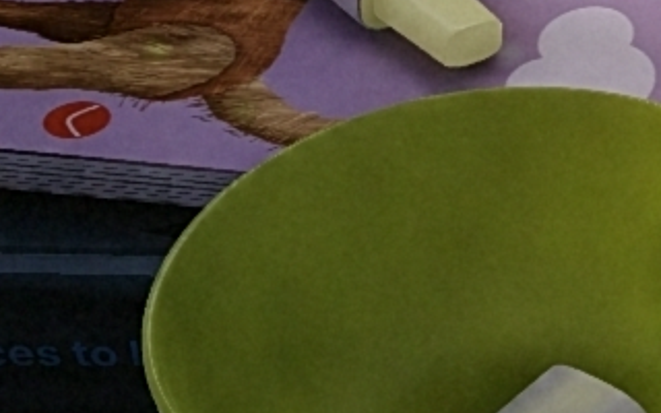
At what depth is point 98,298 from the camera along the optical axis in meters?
0.78

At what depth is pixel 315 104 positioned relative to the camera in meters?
0.80

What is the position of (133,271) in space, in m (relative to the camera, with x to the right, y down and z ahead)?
(-0.037, 0.012, 0.781)

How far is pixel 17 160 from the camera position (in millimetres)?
796

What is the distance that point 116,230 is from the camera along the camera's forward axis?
31.18 inches

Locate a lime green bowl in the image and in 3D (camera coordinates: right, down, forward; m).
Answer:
(265,339), at (-0.011, 0.023, 0.720)

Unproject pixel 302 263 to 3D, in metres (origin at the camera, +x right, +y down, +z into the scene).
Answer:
(-0.005, 0.010, 0.725)

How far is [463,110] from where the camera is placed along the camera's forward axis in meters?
0.72

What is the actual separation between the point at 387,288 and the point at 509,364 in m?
0.03

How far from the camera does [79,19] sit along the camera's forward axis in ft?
2.73

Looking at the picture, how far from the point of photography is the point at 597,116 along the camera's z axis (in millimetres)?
720

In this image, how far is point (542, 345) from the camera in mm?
733

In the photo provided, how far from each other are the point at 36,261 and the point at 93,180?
0.02m
